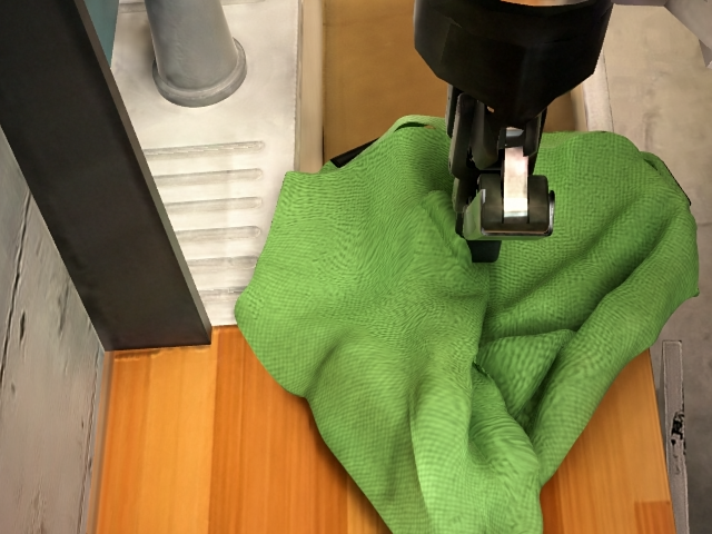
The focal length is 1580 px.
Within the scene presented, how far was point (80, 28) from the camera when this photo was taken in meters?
0.577

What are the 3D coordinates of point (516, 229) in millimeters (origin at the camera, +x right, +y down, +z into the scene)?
(62, -14, 614)

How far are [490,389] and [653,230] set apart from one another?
119 mm

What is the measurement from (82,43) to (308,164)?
0.284 metres

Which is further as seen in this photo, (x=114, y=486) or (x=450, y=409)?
(x=114, y=486)

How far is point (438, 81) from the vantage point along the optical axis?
3.103 ft

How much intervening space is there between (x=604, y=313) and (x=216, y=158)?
226mm

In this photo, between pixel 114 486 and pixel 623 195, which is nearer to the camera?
pixel 114 486

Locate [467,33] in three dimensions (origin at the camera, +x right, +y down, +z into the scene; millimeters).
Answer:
(41, -85, 579)

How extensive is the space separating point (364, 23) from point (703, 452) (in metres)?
0.535

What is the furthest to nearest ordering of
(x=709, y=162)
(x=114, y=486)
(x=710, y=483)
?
(x=709, y=162) → (x=710, y=483) → (x=114, y=486)

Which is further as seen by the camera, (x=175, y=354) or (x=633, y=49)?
(x=633, y=49)

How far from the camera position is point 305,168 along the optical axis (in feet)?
2.751

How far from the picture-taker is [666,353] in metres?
0.723

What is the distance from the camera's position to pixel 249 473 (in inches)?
27.25

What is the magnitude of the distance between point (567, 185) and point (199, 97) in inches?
7.97

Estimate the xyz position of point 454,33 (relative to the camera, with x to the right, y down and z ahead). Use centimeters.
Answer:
(3.6, -8.6, 58.2)

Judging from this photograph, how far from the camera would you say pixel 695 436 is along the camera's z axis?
1.331m

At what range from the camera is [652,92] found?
1566mm

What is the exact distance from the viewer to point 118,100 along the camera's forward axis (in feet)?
2.016

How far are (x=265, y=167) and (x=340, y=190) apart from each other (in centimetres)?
5.0

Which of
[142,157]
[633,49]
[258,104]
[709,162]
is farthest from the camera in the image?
[633,49]

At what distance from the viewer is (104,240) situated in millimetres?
675
